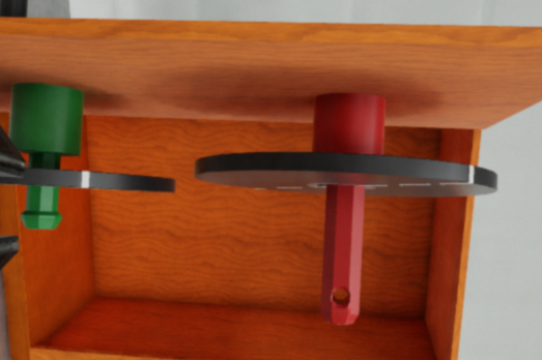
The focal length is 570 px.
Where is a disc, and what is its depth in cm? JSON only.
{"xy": [301, 179], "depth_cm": 24.3}
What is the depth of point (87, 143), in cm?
51.3
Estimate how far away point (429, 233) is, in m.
0.497
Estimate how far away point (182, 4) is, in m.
1.054
